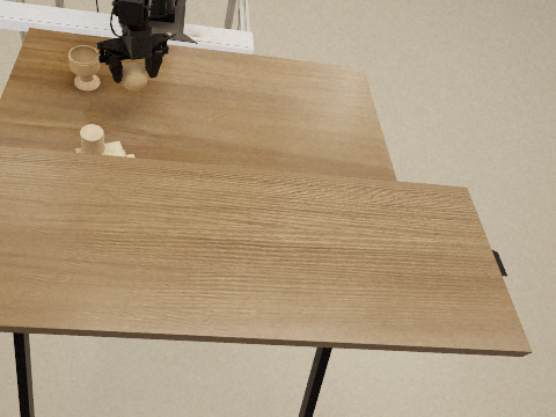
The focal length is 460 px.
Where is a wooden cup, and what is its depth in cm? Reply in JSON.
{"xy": [82, 55], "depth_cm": 73.6}
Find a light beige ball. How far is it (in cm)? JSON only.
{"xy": [139, 79], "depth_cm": 67.1}
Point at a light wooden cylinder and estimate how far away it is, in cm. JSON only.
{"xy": [93, 145], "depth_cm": 58.4}
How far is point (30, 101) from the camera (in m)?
0.721
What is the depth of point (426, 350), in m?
0.435
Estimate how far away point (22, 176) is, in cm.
47.6
